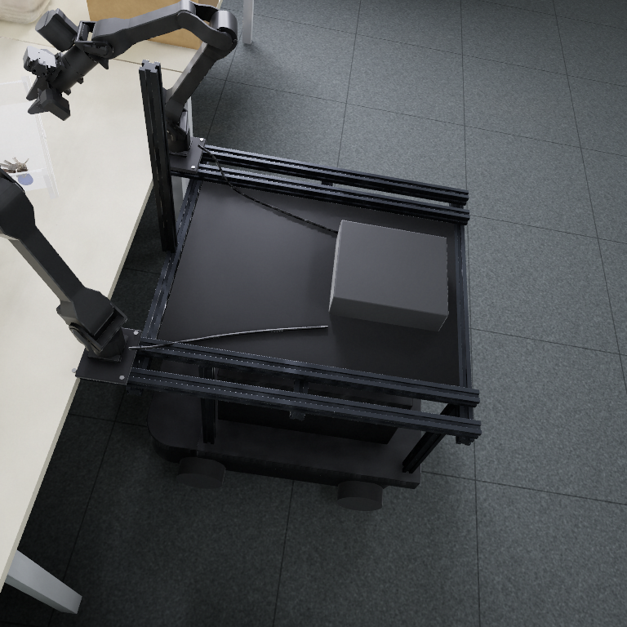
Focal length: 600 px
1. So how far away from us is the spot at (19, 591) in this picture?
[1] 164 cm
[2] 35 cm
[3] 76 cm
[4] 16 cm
1
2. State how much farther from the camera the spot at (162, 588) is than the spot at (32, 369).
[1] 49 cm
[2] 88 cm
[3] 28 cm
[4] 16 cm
1
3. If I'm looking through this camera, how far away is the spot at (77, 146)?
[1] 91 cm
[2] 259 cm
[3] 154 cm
3
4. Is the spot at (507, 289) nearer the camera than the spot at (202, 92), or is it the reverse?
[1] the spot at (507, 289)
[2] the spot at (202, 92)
1
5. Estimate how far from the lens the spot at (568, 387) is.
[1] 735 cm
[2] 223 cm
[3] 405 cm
2
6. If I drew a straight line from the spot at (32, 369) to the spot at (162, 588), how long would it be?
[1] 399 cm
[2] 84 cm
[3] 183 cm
2
